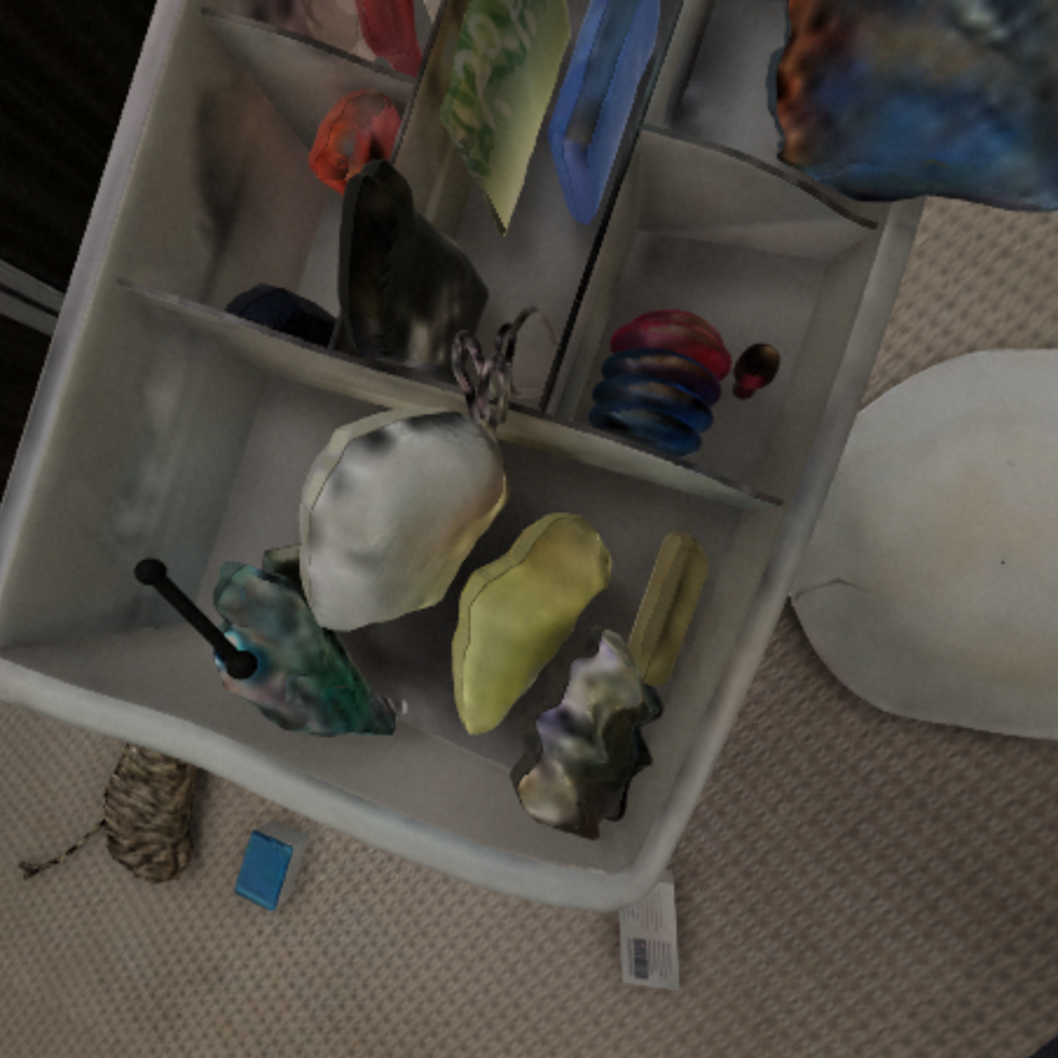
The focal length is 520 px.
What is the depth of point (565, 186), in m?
0.120
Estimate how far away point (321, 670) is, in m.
0.108
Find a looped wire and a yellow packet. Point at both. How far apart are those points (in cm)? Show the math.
Looped wire: at (495, 359), depth ≈ 8.8 cm
Yellow packet: at (544, 562), depth ≈ 10.2 cm
Offset across the image ≈ 3.6 cm
Depth offset = 10.2 - 8.8 = 1.4 cm
Total distance = √(offset across the image² + depth offset²) = √(3.6² + 1.4²) = 3.9 cm
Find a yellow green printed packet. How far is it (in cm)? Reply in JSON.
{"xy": [504, 108], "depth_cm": 11.6}
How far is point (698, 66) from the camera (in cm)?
12.6
